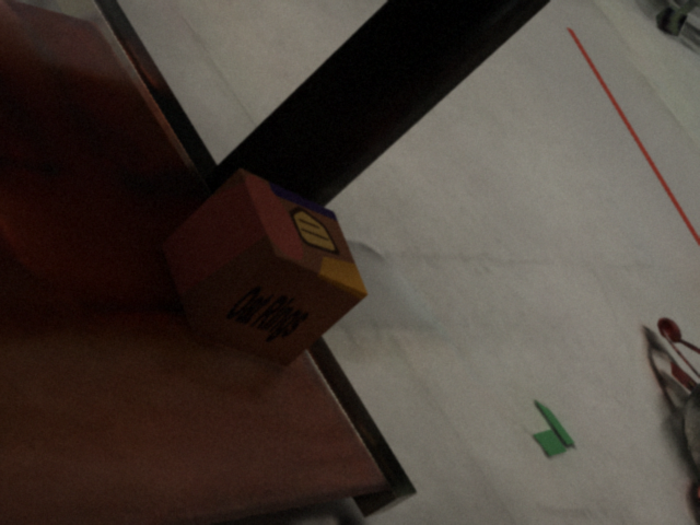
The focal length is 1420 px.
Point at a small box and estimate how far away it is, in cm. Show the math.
Location: (245, 287)
Edges: (200, 207), (323, 334)
Size in pixels = sqrt((323 - 200)^2 + (334 - 207)^2) = 177 px
Actual size ≈ 10.8 cm
Distance from the camera = focal length * actual size / size in pixels = 1420 * 10.8 / 177 = 86.6 cm
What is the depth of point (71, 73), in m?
0.95
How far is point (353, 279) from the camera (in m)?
0.86
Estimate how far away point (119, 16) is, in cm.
104.4
